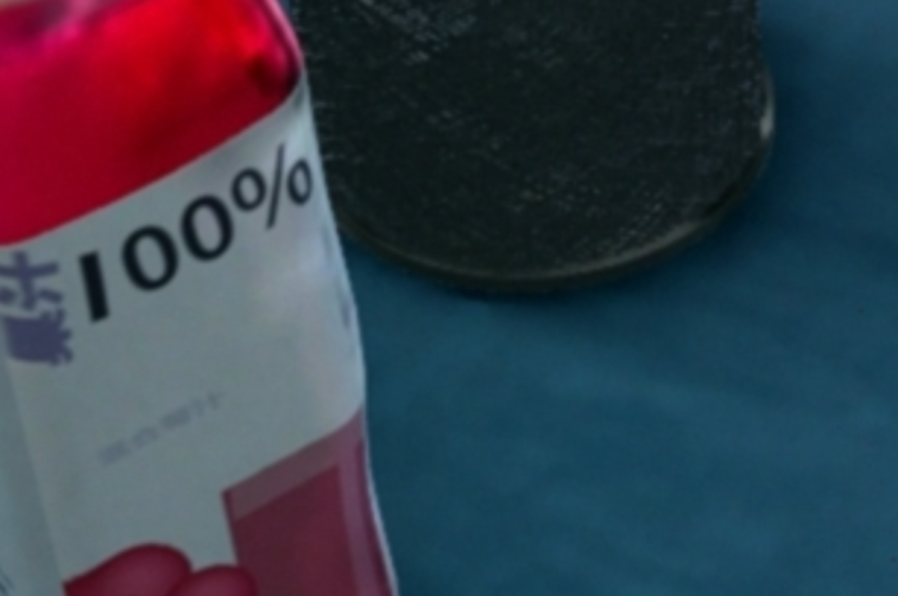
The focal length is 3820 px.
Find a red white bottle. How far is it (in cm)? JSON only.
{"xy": [103, 483], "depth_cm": 52.9}
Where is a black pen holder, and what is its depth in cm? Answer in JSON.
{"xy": [612, 179], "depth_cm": 65.8}
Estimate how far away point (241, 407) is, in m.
0.538
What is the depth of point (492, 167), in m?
0.653
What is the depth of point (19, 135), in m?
0.486
